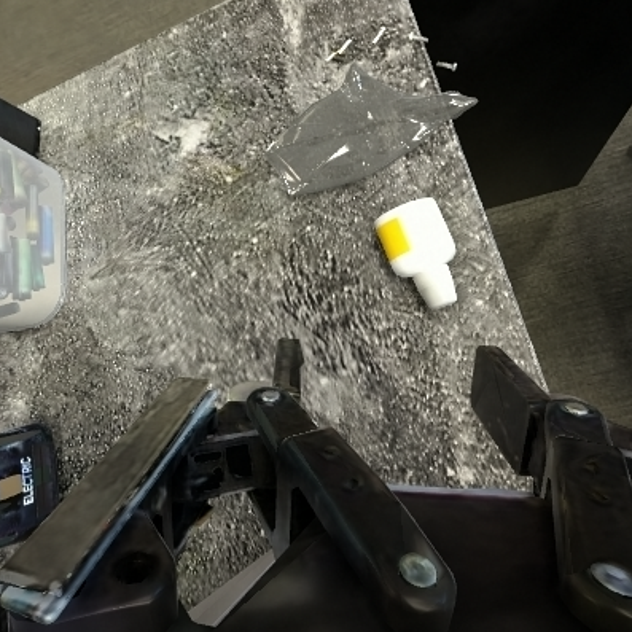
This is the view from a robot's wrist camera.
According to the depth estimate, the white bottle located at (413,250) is 318 mm from the camera.
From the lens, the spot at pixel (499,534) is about 89 mm away.
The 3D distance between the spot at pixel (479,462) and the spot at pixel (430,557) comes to 268 mm.
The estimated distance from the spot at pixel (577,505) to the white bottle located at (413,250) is 243 mm.
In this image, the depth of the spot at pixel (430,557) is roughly 74 mm.
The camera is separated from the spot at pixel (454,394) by 329 mm.
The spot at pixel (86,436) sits 398 mm from the camera.
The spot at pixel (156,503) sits 94 mm from the camera.
